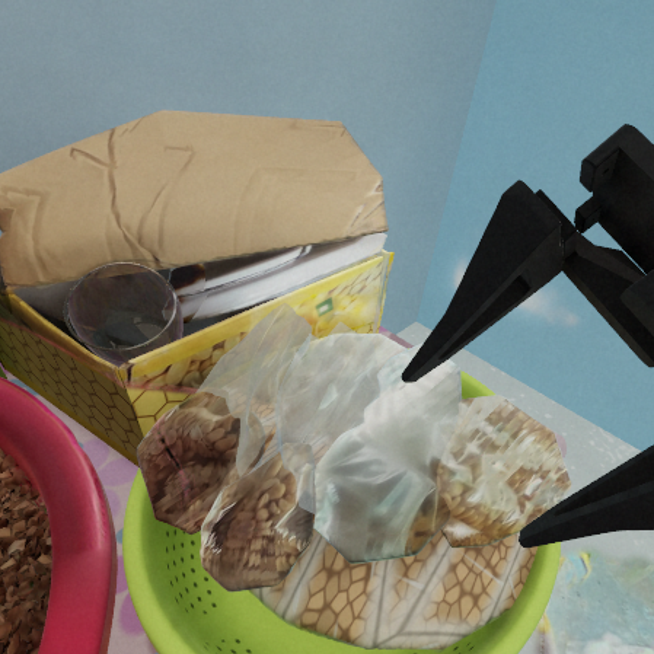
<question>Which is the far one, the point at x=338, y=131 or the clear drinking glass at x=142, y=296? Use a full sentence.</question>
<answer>Of the point at x=338, y=131 and the clear drinking glass at x=142, y=296, the one farther from the camera is the point at x=338, y=131.</answer>
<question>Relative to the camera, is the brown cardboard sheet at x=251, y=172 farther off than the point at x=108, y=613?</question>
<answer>Yep.</answer>
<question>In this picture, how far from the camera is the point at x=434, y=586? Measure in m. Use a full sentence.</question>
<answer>The point at x=434, y=586 sits 0.281 meters from the camera.</answer>
